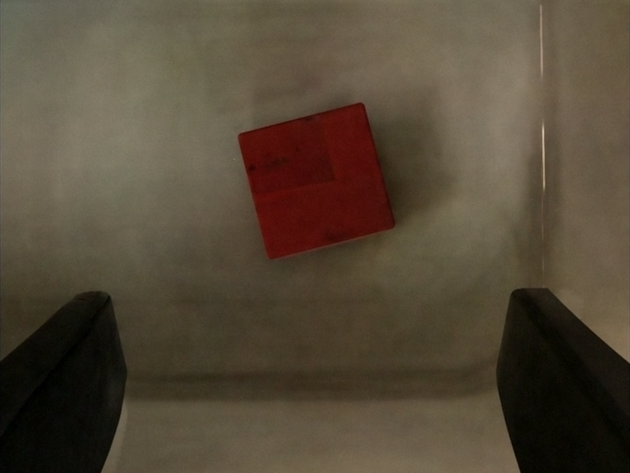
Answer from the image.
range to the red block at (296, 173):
9in
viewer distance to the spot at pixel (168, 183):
11in
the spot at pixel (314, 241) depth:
9in
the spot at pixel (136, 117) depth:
11in
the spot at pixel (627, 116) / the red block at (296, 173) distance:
5in
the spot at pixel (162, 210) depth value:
11in
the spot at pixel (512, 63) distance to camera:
11in
